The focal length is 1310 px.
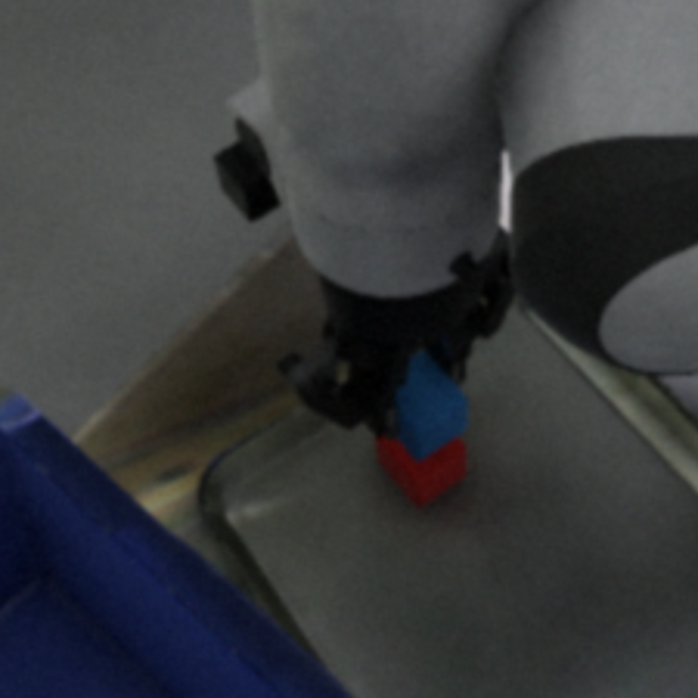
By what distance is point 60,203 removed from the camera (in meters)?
1.826

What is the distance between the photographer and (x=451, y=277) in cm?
53.2

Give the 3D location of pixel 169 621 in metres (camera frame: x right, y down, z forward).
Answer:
(-0.085, 0.128, 0.618)

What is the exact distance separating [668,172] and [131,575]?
13.57 inches

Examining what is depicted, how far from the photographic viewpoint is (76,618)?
744 mm

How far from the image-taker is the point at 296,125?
1.509 feet

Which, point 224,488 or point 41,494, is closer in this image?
point 41,494

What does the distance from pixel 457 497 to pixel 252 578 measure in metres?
0.125

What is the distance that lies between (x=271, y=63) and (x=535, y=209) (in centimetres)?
10.8

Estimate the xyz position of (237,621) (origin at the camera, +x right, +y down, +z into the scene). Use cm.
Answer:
(-4.9, 11.7, 56.9)

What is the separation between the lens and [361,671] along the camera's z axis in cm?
70.8

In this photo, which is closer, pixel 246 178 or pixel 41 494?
pixel 246 178

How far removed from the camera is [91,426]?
799 millimetres

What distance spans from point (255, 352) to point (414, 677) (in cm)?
22.4

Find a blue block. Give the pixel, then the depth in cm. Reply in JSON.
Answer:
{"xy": [426, 414], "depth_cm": 67.3}

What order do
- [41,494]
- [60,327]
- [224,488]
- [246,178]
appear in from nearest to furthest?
[246,178] → [41,494] → [224,488] → [60,327]

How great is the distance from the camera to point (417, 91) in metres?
0.431

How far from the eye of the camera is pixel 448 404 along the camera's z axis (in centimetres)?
67.4
